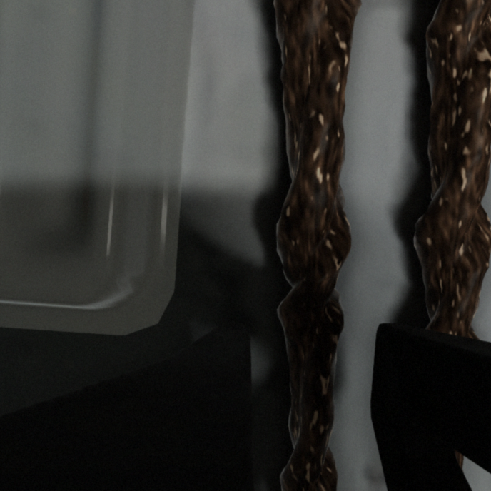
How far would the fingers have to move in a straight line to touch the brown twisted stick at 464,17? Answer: 53 millimeters
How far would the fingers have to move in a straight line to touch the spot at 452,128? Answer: 39 millimeters
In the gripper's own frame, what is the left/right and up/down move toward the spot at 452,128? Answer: 21 millimeters right, 31 millimeters up
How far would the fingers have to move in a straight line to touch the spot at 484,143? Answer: 39 millimeters
